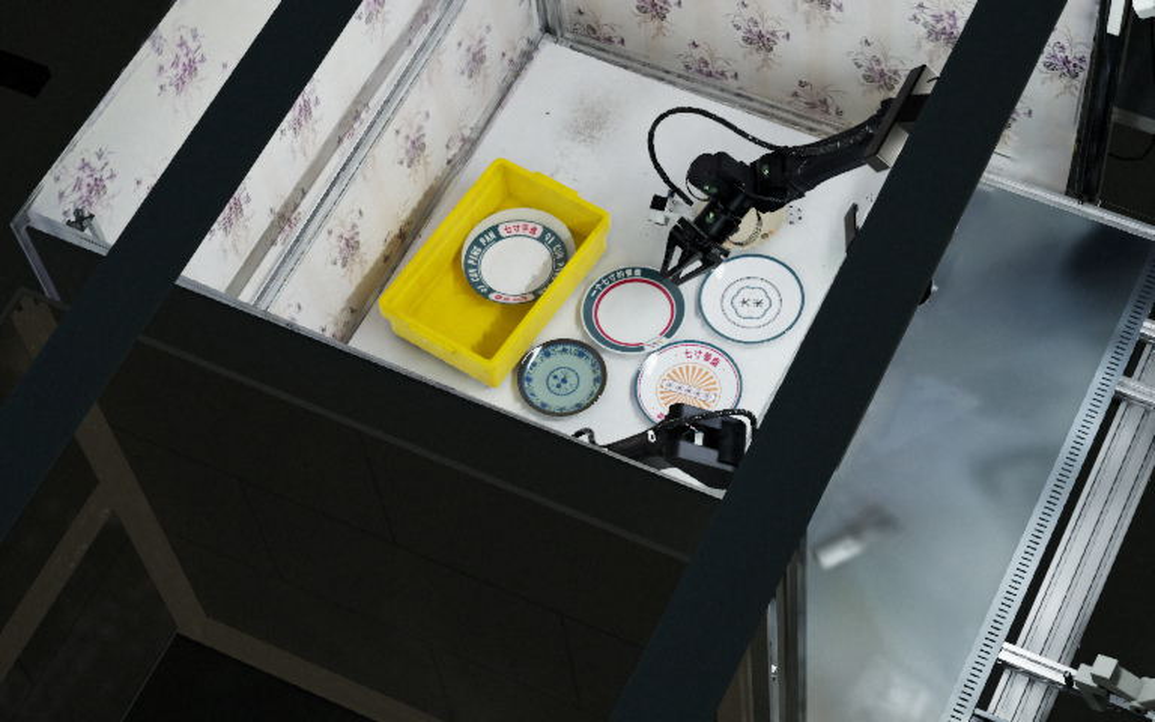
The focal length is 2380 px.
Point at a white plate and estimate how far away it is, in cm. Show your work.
Location: (761, 291)
Opposite edges: (697, 299), (804, 299)
Size in pixels = 804 - 697 = 107 px
True size ~ 18.3 cm
Depth = focal length * true size / size in pixels = 2380 * 18.3 / 107 = 407.0 cm
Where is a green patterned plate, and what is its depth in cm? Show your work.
Location: (551, 384)
Opposite edges: (517, 377), (607, 377)
Size in pixels = 607 - 517 = 90 px
True size ~ 15.3 cm
Depth = focal length * true size / size in pixels = 2380 * 15.3 / 90 = 404.6 cm
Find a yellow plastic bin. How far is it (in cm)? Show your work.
Location: (436, 295)
Opposite edges: (430, 353), (562, 185)
Size in pixels = sqrt((562 - 430)**2 + (353 - 185)**2) = 214 px
True size ~ 37.5 cm
Depth = focal length * true size / size in pixels = 2380 * 37.5 / 214 = 417.1 cm
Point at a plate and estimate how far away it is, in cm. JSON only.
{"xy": [563, 230], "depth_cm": 417.2}
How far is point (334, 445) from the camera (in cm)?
303.8
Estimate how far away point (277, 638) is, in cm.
383.6
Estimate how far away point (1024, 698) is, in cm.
369.3
